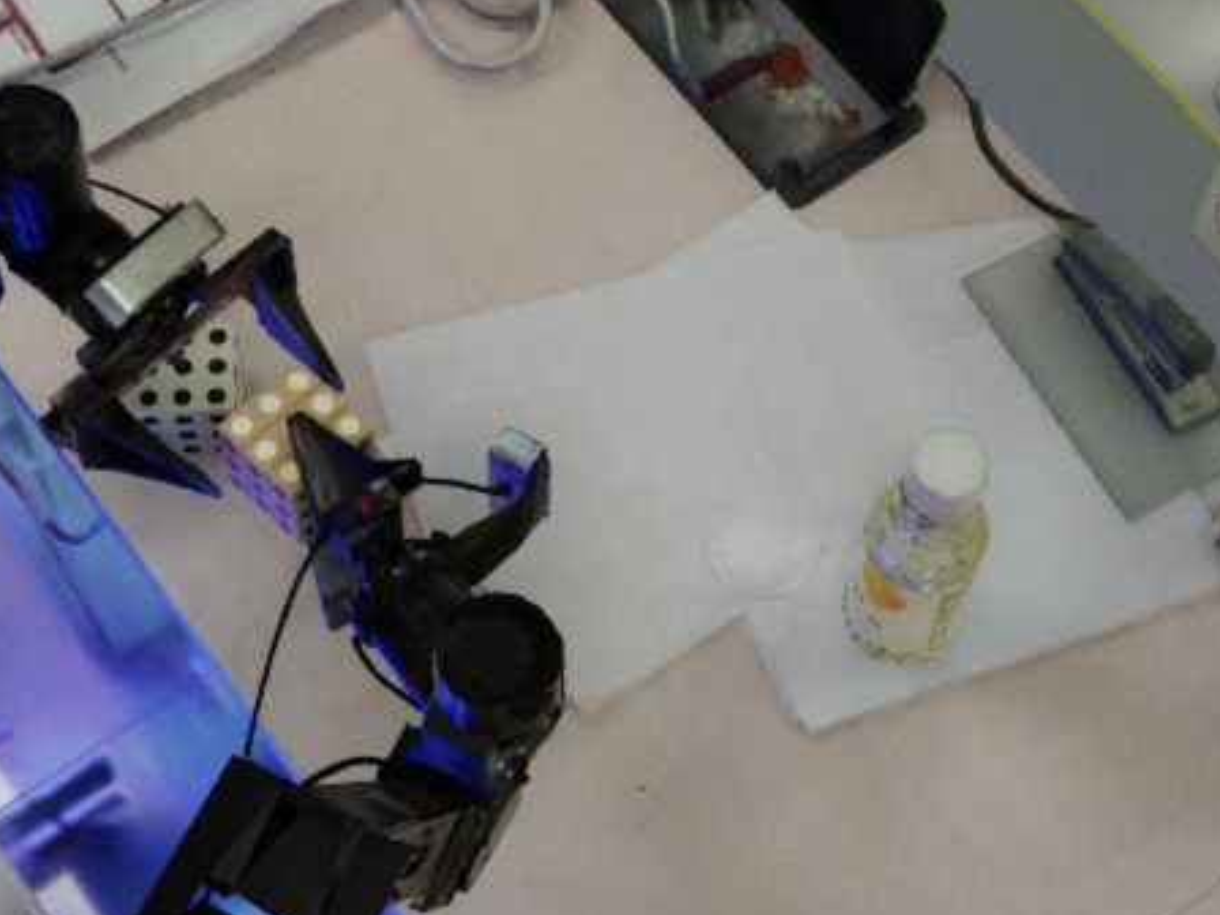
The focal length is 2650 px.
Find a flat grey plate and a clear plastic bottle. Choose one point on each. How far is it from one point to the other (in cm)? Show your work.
Flat grey plate: at (1049, 336), depth ≈ 158.4 cm
Clear plastic bottle: at (891, 603), depth ≈ 142.5 cm
Difference in the image plane ≈ 19.5 cm
Depth difference = 158.4 - 142.5 = 15.9 cm
Total distance = sqrt(difference in the image plane^2 + depth difference^2) = sqrt(19.5^2 + 15.9^2) = 25.2 cm
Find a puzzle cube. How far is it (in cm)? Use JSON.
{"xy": [243, 431], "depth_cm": 135.5}
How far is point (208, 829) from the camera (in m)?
1.053
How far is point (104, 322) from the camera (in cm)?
138.7
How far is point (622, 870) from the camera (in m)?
1.453
